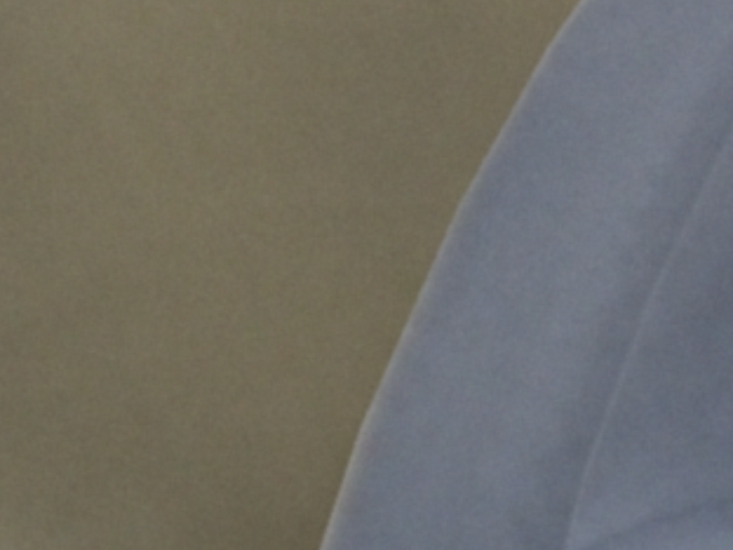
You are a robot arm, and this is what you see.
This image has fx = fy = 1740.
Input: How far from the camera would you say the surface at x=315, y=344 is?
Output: approx. 35.6 cm
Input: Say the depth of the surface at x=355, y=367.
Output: approx. 35.5 cm
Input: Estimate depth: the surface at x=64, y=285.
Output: approx. 35.4 cm
